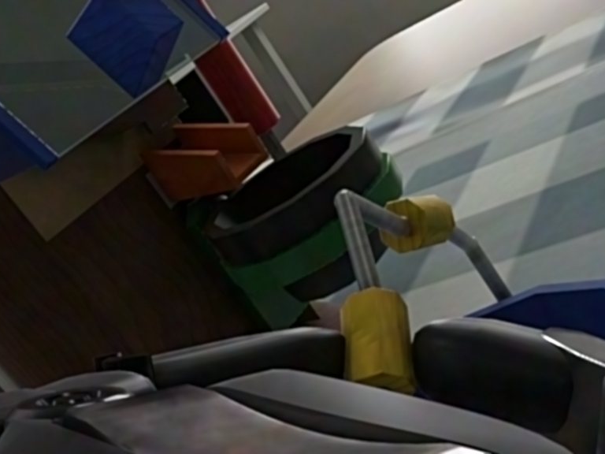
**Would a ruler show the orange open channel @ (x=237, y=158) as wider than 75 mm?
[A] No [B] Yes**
A

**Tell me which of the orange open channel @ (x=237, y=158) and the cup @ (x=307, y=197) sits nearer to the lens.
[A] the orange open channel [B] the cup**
B

